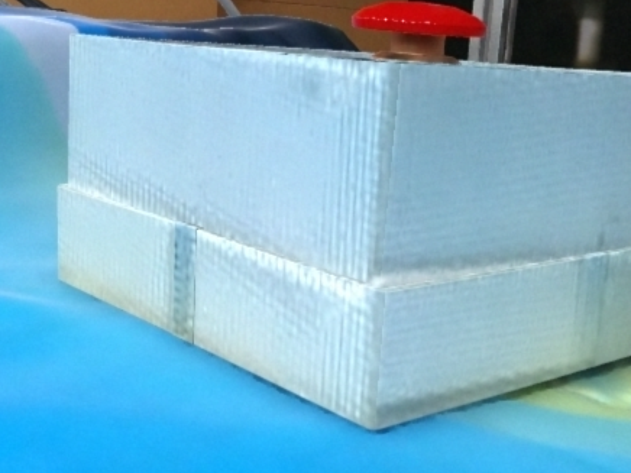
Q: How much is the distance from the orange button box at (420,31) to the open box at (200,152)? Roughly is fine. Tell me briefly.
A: That's roughly 3 inches.
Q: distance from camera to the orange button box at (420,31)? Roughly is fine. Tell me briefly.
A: Close to 11 inches.
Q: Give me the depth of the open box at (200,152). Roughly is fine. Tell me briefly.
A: 10 inches.
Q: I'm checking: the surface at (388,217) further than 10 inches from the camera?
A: no
